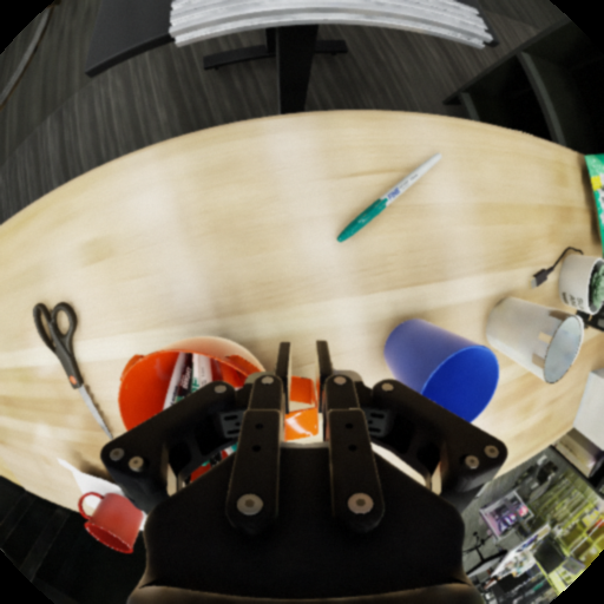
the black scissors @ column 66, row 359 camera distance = 226 millimetres.
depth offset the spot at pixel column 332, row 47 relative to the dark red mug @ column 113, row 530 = 626 millimetres.
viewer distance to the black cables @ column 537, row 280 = 245 millimetres.
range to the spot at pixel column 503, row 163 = 219 millimetres.
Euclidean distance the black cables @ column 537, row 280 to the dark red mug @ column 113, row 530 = 682 millimetres.
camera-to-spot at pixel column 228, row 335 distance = 244 millimetres.
